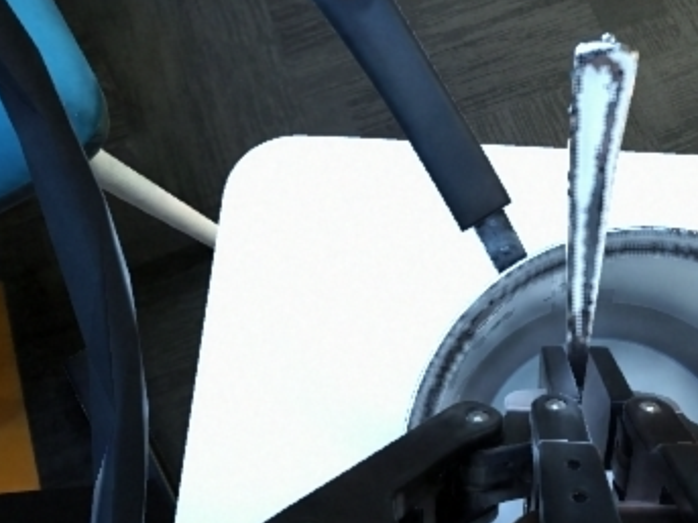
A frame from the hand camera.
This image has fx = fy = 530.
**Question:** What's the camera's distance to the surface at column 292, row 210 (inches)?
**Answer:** 13.1

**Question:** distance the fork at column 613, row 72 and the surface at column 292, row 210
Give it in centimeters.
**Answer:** 22.4

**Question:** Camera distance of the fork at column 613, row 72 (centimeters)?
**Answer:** 13.1

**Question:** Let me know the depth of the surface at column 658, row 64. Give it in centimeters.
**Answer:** 97.8

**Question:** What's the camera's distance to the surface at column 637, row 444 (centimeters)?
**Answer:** 9.8

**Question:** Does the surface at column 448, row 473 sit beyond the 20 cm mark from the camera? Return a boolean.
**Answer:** false

